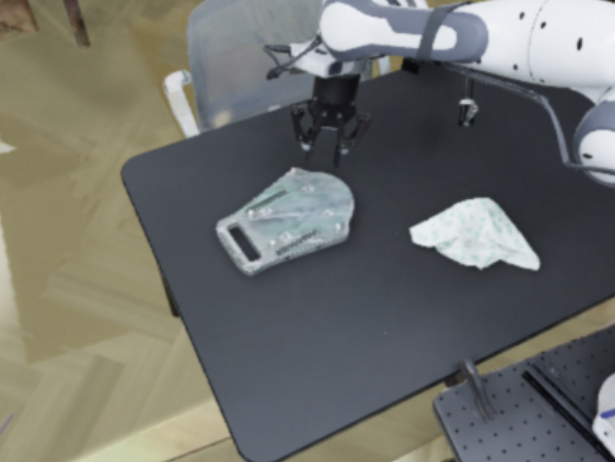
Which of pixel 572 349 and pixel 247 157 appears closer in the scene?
pixel 572 349

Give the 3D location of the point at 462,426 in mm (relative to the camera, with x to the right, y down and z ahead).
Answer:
(265, 335, 1160)

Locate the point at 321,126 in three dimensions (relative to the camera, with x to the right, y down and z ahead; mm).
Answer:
(24, -177, 1151)

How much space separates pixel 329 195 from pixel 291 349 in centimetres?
33.2

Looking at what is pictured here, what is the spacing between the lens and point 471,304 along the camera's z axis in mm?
1299

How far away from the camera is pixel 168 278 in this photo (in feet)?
4.238

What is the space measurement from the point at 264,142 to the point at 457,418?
2.274 feet

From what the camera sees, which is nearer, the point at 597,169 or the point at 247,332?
the point at 597,169

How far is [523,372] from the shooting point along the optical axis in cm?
121.5

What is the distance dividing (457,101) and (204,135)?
0.584 metres

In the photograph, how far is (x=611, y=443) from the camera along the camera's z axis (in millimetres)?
1100

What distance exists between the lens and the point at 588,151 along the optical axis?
76.3 centimetres

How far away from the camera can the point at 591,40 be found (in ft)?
2.493

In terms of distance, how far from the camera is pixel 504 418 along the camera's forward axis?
3.840ft

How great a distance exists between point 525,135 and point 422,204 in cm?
32.1

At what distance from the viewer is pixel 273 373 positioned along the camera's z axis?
3.960ft
